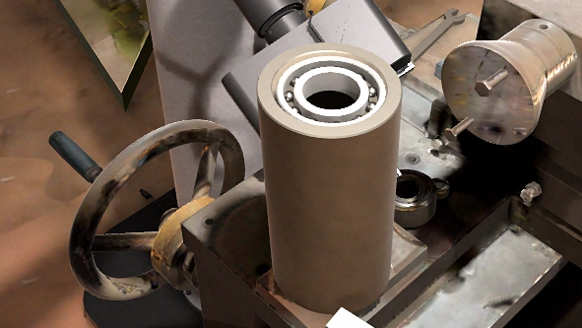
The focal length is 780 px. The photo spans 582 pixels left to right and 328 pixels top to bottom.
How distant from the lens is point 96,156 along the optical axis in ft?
5.66

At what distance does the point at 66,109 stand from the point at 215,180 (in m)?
0.81

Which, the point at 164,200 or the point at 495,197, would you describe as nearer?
the point at 495,197

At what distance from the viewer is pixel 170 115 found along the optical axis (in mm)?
1101

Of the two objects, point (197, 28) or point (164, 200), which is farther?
point (164, 200)

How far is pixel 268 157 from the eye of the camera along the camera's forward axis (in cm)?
50.6

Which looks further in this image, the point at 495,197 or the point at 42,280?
the point at 42,280

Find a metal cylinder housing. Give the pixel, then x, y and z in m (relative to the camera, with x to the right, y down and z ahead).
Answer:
[340,235], at (0.033, 0.048, 0.523)

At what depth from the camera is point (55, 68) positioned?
1.94 m

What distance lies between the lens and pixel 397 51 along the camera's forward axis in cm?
65.0

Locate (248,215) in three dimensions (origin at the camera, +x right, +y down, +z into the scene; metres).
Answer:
(-0.036, 0.044, 0.669)

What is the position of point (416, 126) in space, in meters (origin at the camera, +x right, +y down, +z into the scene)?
(0.119, -0.036, 0.746)

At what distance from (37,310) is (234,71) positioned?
96.2 cm

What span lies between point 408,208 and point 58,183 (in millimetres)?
1185

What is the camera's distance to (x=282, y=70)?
1.676 ft

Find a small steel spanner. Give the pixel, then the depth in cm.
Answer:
[449, 17], 82.4 cm

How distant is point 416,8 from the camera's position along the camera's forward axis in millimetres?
2115

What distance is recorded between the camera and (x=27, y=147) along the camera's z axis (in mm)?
1745

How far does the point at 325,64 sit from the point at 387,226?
0.12 metres
